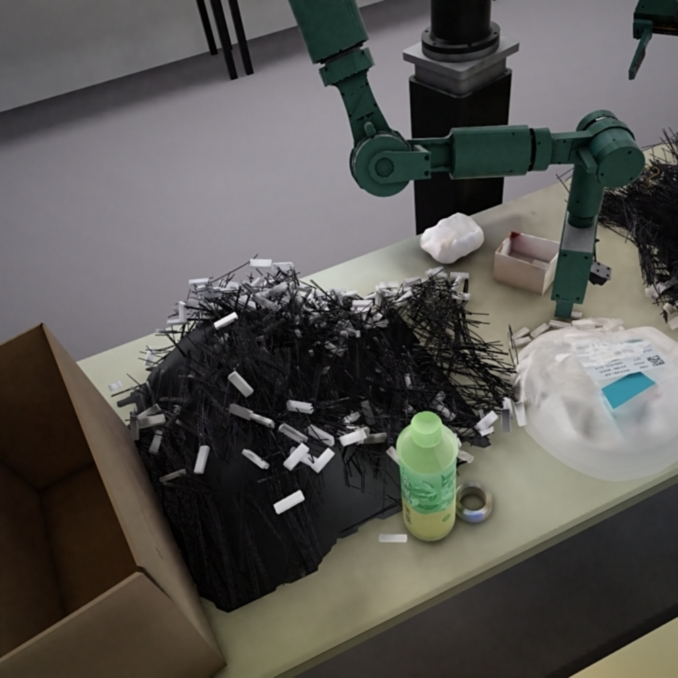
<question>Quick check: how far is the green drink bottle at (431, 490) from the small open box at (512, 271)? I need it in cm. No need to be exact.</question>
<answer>50</answer>
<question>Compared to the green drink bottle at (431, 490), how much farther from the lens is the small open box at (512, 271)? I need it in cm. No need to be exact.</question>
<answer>37</answer>
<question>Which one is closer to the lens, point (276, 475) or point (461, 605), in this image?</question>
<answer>point (276, 475)</answer>
